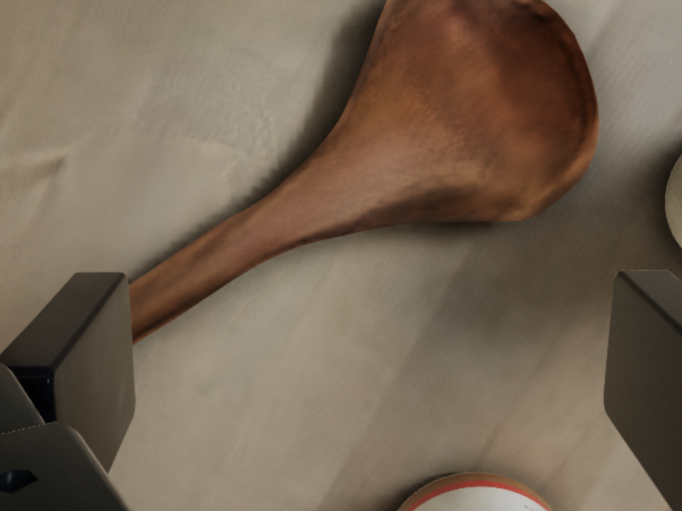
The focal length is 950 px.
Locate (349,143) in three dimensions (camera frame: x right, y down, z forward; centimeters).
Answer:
(0.2, -3.0, 25.3)

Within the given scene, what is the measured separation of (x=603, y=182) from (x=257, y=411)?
120mm

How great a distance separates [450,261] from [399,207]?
0.03m

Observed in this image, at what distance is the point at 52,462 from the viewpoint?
6.3 cm

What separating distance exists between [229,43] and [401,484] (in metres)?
0.14

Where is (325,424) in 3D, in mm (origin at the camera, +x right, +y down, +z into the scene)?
(-5, 50, 284)

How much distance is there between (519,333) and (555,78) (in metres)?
0.07

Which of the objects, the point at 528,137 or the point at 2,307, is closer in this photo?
the point at 528,137

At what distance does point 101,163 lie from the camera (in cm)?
26.8

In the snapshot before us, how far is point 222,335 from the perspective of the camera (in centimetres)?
27.9

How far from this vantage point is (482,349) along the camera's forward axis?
278 mm

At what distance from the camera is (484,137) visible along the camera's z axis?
0.848 ft

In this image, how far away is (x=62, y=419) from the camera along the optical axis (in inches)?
3.88

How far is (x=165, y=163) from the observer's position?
0.27 meters

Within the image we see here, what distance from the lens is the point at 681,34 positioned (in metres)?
0.26

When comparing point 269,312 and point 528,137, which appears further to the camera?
point 269,312

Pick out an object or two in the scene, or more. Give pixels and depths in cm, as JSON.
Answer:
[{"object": "wooden spoon", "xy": [435, 75], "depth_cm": 25.5}]
